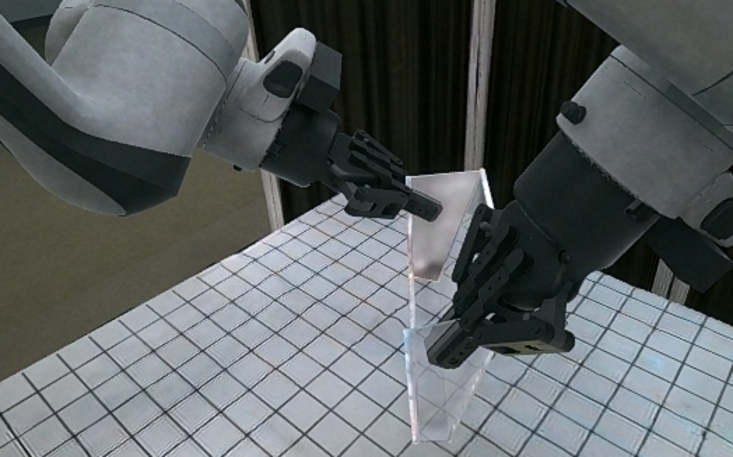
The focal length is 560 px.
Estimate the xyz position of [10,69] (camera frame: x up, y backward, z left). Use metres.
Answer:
(0.076, -0.274, 0.166)

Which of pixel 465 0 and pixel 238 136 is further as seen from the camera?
pixel 465 0

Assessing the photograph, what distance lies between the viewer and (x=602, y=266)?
0.307 meters

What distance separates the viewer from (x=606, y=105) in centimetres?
27.3

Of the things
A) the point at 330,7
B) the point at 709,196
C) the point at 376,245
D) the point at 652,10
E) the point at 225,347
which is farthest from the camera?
the point at 330,7

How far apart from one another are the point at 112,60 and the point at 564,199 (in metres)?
0.272

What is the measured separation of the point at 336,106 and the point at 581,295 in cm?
66.2

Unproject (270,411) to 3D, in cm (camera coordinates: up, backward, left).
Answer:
(-20.2, -65.1, 10.4)

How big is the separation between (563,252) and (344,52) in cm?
90.9

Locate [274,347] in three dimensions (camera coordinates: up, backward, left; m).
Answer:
(-0.147, -0.730, 0.112)

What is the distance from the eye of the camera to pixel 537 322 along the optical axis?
0.302 m

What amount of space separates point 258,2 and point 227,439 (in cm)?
77.2

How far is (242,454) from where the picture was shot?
61.1 centimetres

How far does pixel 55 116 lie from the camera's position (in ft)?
0.989

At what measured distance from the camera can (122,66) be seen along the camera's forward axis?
0.338 meters

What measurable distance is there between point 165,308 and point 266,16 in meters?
0.579

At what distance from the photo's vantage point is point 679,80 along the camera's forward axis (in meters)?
0.199

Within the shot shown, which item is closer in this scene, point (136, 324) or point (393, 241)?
point (136, 324)

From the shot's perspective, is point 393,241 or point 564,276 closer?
point 564,276

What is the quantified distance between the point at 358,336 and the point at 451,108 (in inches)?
26.70

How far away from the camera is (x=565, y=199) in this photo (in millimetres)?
292

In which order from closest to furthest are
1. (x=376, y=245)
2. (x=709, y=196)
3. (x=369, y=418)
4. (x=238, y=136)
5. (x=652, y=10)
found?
(x=652, y=10) → (x=709, y=196) → (x=238, y=136) → (x=369, y=418) → (x=376, y=245)

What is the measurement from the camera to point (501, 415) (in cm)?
61.8
